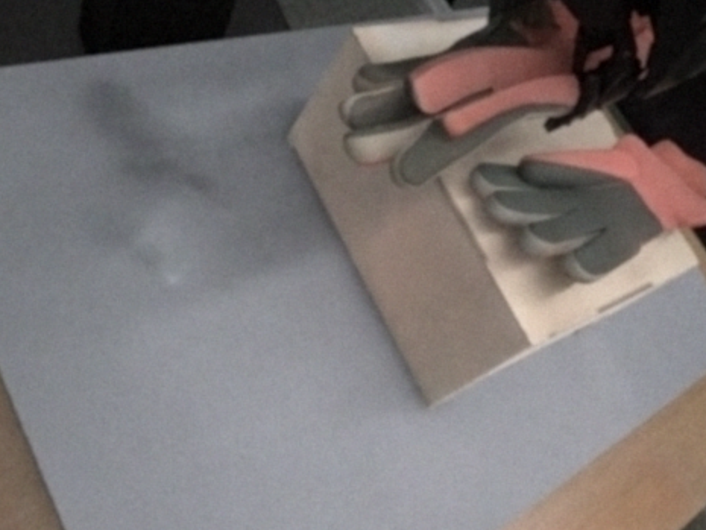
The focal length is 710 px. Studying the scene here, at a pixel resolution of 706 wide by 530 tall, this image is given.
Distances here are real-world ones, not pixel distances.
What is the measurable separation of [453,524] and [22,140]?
17.41 inches

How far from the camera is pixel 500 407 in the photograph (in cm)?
61.2

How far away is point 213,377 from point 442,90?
10.73 inches

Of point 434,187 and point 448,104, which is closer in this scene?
point 448,104

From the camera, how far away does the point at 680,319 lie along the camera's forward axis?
29.78 inches

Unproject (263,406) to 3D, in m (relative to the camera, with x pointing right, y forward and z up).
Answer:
(-0.066, 0.529, -0.105)

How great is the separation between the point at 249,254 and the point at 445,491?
0.24 metres

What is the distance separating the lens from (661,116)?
61.51 inches

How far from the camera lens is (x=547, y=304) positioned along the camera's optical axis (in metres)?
0.48

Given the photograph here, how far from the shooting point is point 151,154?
0.59 metres

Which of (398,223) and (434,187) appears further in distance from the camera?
(398,223)

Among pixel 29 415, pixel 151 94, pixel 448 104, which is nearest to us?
pixel 448 104

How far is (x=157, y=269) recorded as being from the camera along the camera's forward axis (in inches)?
21.39

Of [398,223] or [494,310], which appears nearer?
[494,310]

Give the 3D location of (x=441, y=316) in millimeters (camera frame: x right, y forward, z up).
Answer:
(67, 532, -39)

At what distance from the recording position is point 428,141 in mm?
374

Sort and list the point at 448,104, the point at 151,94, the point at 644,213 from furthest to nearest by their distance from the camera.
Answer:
the point at 151,94, the point at 644,213, the point at 448,104

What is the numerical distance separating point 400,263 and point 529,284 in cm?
11.2

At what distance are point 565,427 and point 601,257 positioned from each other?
0.752ft

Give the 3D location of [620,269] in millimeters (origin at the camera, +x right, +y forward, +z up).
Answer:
(202, 527, -3)

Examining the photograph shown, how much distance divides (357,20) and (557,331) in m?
1.39

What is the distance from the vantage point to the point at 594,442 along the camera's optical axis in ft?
2.09

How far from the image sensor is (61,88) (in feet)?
1.90
